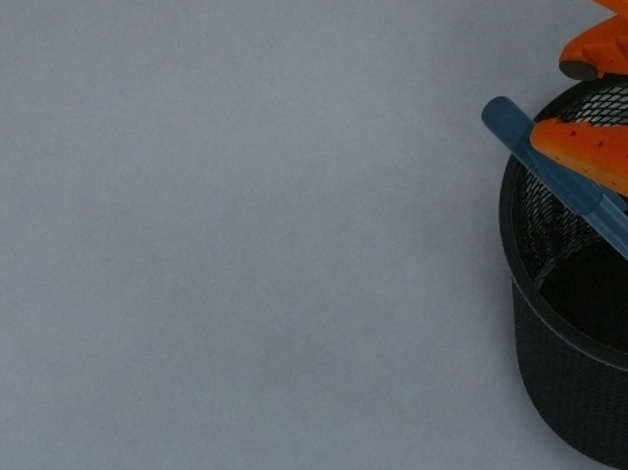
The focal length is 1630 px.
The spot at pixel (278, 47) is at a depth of 58 centimeters.
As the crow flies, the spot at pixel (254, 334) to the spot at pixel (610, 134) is 19 centimeters.
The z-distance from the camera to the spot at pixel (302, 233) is 55 centimeters.
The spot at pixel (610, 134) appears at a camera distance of 38 centimeters.
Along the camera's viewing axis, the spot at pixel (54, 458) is 53 centimeters out.
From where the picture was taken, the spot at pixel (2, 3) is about 60 centimeters away.
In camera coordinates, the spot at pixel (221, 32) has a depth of 59 centimeters.
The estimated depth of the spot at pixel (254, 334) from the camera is 54 centimeters.
